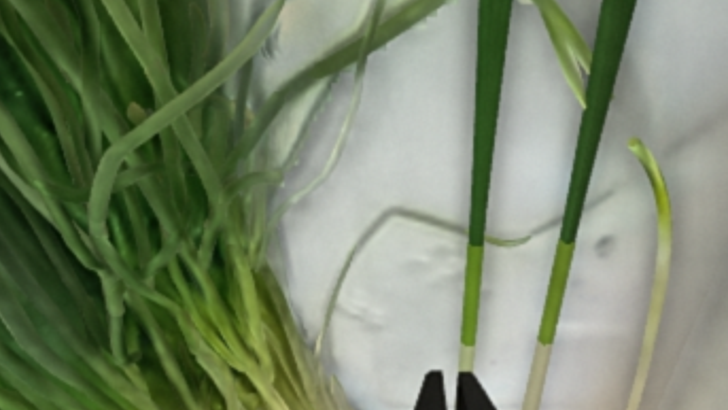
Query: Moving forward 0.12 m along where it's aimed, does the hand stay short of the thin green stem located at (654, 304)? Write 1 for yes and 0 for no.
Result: 0
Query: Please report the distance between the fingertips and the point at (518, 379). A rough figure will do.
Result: 0.13 m
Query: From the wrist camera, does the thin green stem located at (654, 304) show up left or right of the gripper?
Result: Right
